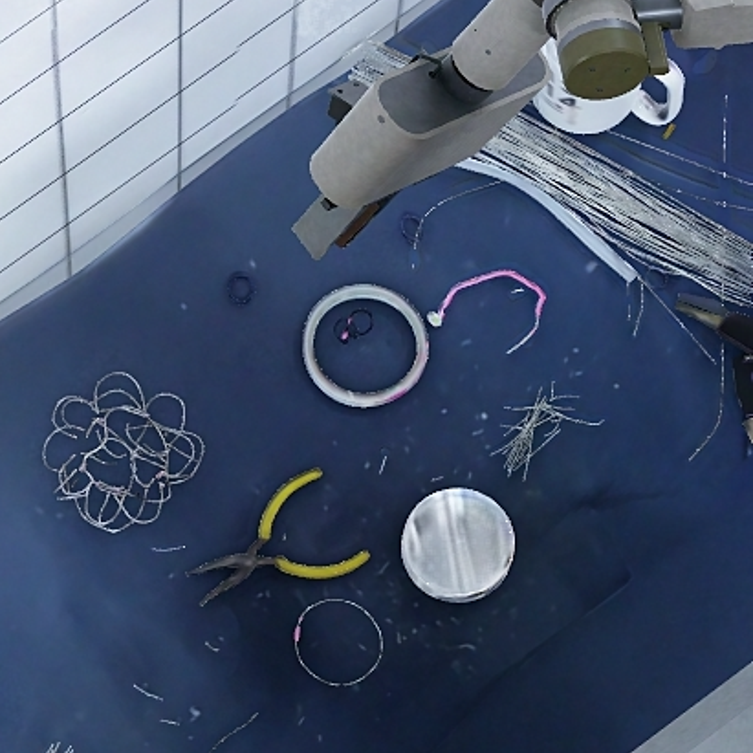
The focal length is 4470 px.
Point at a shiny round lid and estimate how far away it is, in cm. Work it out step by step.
Position in the image: (451, 550)
Edges: (458, 487), (458, 602)
Apparent size = 602 - 487 = 115 px
Physical size: about 8.2 cm
Depth = focal length * physical size / apparent size = 4470 * 8.2 / 115 = 318.7 cm
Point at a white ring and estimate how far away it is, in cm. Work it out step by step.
Position in the image: (325, 305)
Edges: (302, 345), (428, 345)
Apparent size = 428 - 302 = 126 px
Physical size: about 9.1 cm
Depth = focal length * physical size / apparent size = 4470 * 9.1 / 126 = 322.8 cm
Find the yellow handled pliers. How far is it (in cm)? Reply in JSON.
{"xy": [253, 561], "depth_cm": 316.4}
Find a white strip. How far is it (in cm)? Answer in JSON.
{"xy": [603, 251], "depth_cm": 324.2}
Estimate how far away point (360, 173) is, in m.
2.736
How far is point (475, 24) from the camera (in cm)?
271.4
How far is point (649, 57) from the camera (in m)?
2.617
